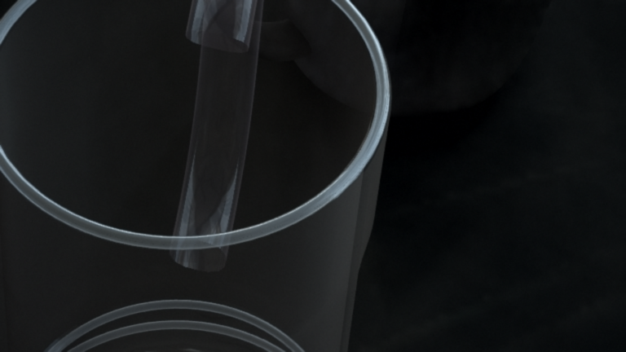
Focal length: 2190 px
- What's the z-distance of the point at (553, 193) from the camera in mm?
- Approximately 647 millimetres.
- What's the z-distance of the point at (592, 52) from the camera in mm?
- Approximately 685 millimetres.
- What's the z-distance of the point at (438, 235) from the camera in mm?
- Approximately 634 millimetres.
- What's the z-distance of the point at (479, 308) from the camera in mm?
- Approximately 618 millimetres.
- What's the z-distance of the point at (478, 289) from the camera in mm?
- Approximately 622 millimetres.
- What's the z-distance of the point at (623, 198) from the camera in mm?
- Approximately 648 millimetres.
